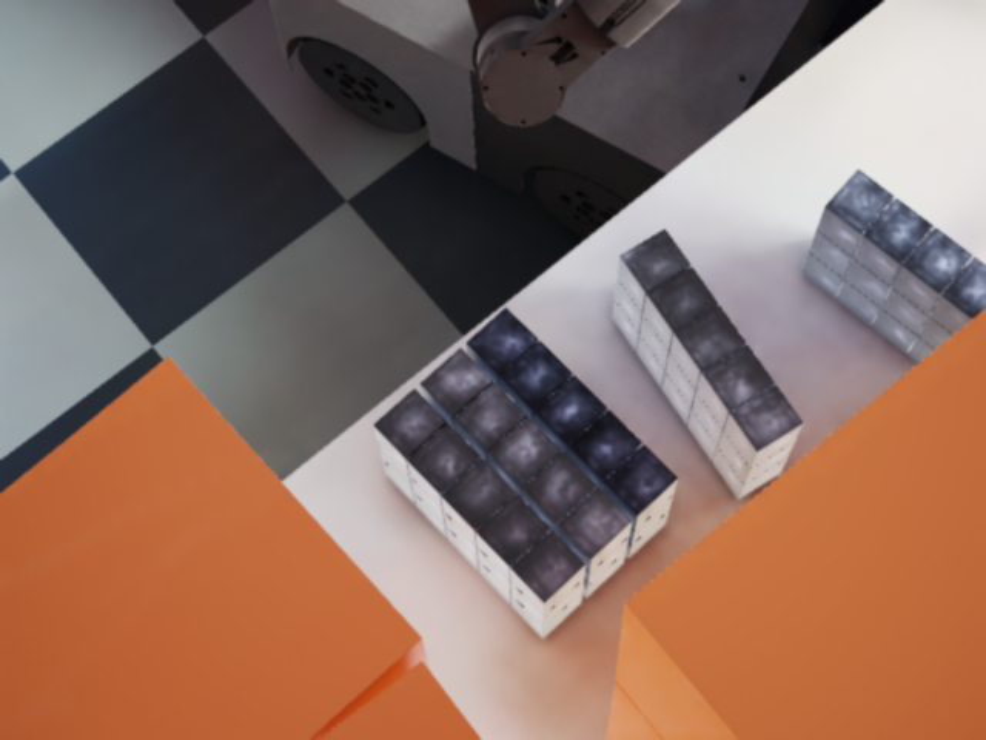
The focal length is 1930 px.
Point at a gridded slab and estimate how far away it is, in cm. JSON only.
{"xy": [697, 364], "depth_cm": 148.1}
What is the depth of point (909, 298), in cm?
154.0
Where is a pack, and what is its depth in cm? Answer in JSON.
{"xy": [462, 512], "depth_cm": 144.8}
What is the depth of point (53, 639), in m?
1.058
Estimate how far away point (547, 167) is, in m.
2.347
